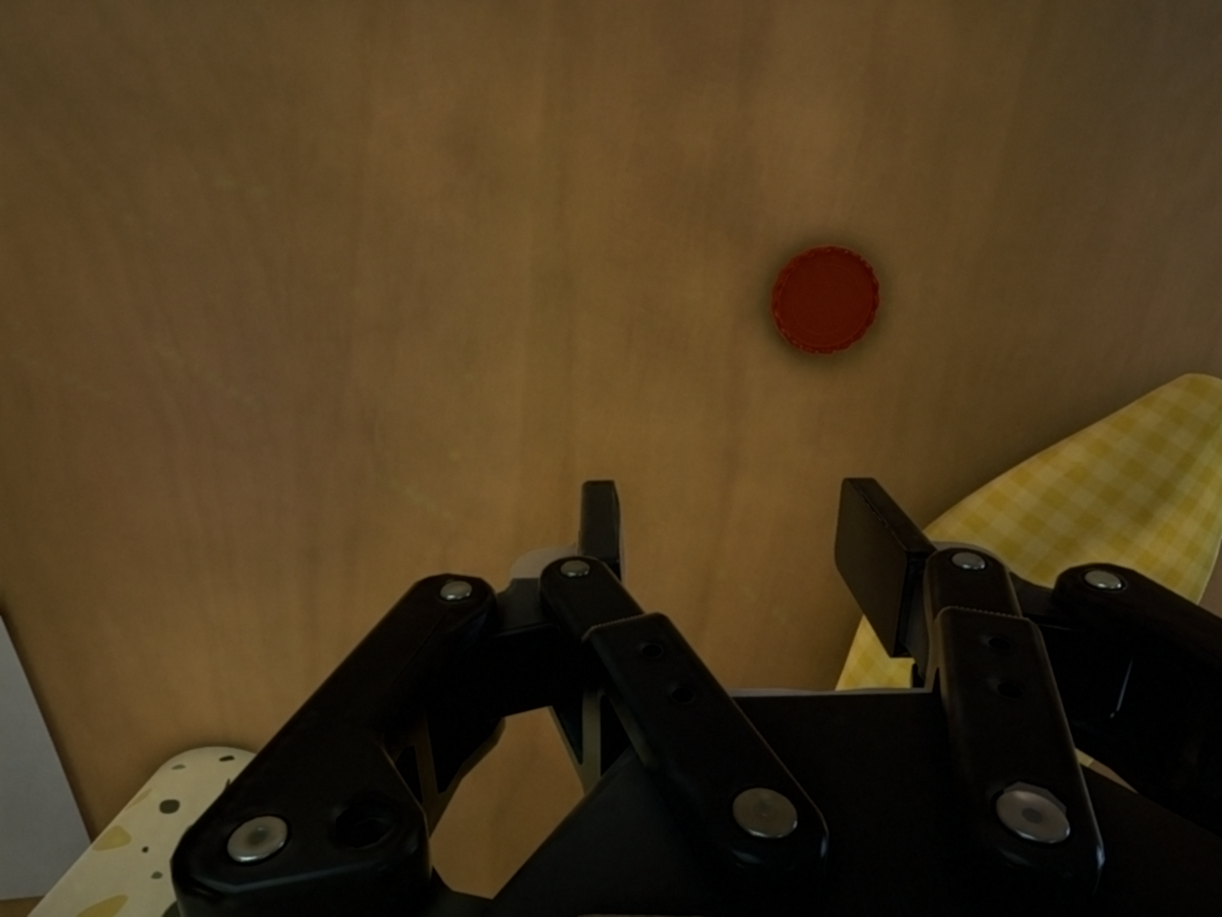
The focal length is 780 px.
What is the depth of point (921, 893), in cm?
7.1
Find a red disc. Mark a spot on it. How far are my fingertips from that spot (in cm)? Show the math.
Where the fingertips would meet: pixel (724, 513), depth ≈ 17.3 cm
Red disc: pixel (829, 298), depth ≈ 22.9 cm
Ahead = object depth − fingertip depth = 22.9 − 17.3 = 5.6 cm
Right of the fingertips ≈ 3.9 cm
Down from the fingertips ≈ -5.9 cm
Straight-line distance = √(ahead² + right² + down²) = √(5.6² + 3.9² + (-5.9)²) = 9.0 cm
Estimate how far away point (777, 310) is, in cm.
22.8
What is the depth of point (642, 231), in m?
0.224
